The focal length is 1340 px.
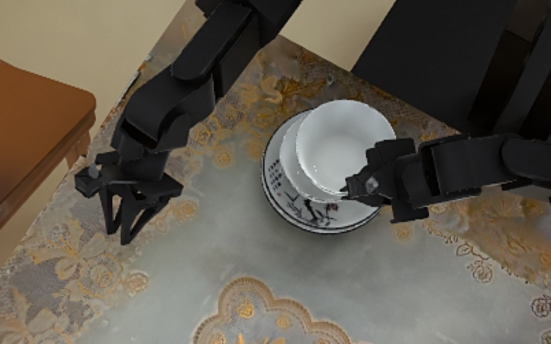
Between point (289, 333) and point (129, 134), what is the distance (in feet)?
1.212

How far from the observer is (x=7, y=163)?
86.21 inches

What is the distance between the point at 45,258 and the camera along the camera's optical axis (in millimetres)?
1837

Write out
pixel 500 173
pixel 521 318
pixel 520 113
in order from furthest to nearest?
pixel 520 113 → pixel 521 318 → pixel 500 173

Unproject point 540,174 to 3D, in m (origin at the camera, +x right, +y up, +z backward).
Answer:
(0.314, -0.003, -1.597)

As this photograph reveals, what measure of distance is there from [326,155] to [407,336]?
268mm

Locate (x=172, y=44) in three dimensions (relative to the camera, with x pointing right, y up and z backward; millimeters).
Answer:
(-152, 187, -1966)

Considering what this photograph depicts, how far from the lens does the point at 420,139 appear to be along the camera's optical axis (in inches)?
75.74

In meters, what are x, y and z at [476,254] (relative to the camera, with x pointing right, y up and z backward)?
(0.277, -0.113, -1.862)

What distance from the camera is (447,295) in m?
1.839

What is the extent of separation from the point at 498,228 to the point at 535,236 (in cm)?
5.2

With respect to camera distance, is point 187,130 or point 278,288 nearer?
point 187,130

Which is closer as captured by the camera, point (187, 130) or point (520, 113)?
point (187, 130)

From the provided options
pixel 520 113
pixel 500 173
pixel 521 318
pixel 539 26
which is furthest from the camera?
pixel 520 113

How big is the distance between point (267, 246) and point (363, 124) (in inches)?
8.83

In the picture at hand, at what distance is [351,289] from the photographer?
6.025ft

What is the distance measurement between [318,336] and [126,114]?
16.26 inches

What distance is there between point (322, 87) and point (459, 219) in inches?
10.87

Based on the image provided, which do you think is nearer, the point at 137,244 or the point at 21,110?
the point at 137,244

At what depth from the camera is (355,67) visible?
2.502 metres

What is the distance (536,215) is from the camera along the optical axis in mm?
1887

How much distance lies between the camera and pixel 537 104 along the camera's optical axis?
228.7 centimetres

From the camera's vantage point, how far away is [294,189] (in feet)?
6.101
